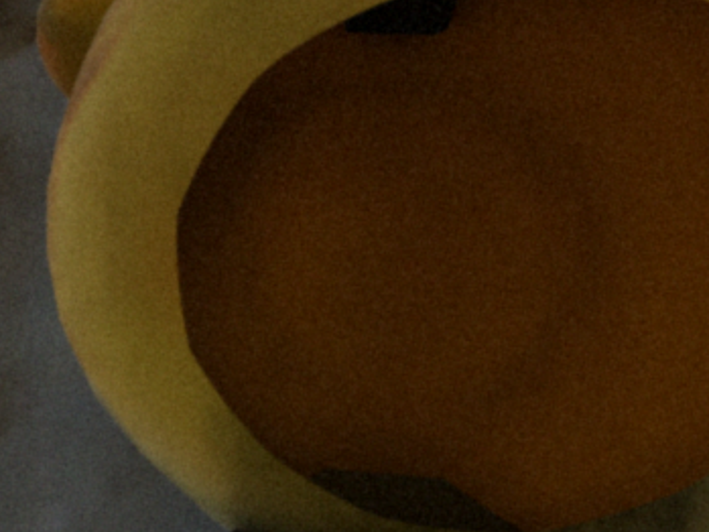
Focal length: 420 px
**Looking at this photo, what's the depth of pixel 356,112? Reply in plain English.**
That's 6.5 centimetres.

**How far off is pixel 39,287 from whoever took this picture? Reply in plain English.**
9.4 centimetres from the camera.

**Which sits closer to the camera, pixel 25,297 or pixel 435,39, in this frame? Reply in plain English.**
Pixel 435,39 is nearer.

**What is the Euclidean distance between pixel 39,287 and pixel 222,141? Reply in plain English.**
Approximately 6.6 centimetres.

